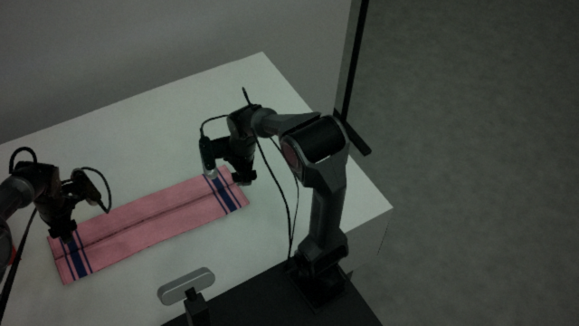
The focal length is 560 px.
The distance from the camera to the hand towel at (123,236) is 1.33 meters.
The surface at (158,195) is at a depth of 1.41 meters.
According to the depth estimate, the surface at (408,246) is 2.22 meters from the camera.
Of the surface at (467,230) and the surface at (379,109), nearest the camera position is the surface at (467,230).
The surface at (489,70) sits 2.88 meters from the camera.
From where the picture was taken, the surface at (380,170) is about 2.45 meters away.
